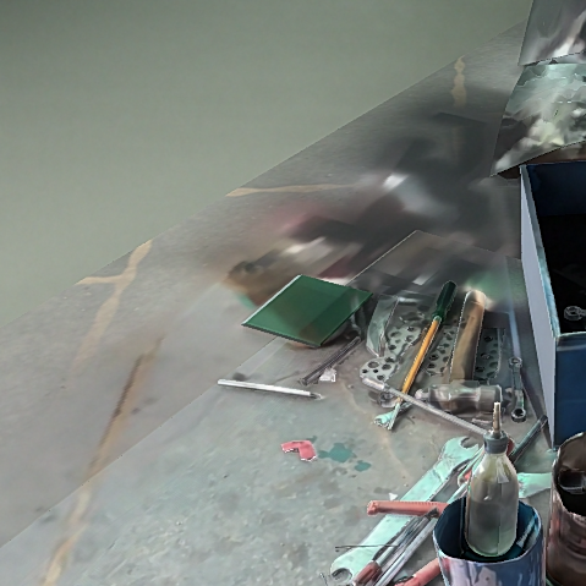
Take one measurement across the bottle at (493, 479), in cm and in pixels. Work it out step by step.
Physical size ≈ 4.9 cm
Edges: (468, 477), (518, 481)
Size in the image = √((518 - 468)² + (481 - 477)²) = 50 px
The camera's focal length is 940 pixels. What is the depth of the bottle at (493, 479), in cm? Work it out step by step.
Depth = focal length · physical size / size in the image = 940 · 4.9 / 50 = 92.1 cm
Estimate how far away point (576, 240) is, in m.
1.445
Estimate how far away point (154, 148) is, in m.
2.093
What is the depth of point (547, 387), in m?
1.218
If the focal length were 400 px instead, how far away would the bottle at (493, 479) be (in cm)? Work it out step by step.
Depth = focal length · physical size / size in the image = 400 · 4.9 / 50 = 39.2 cm
